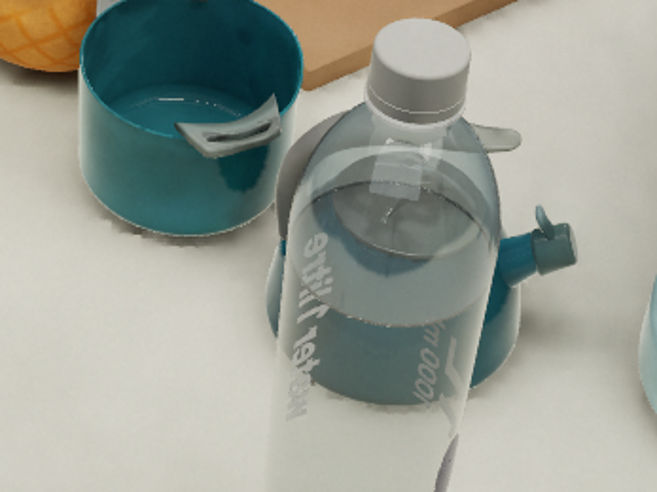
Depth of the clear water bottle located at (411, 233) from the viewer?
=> approx. 566 millimeters
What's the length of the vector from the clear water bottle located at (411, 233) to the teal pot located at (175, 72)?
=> approx. 417 millimeters
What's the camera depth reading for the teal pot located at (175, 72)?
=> approx. 958 millimeters
